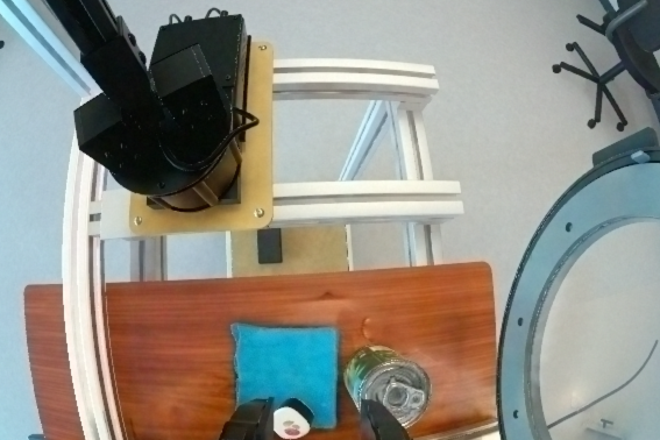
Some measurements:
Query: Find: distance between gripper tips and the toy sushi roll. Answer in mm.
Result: 130mm
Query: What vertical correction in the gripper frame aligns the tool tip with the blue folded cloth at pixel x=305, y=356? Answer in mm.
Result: down by 17mm
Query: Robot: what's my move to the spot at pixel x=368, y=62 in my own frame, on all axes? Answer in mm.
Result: right by 58mm / up by 311mm / forward by 168mm
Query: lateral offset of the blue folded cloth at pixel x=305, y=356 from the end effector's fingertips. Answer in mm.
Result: left by 13mm
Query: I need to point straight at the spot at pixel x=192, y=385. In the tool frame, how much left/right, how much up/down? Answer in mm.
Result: left by 136mm / down by 55mm
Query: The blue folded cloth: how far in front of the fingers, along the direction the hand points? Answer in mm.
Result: 148mm
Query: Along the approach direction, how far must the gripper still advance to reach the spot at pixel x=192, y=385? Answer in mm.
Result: 141mm
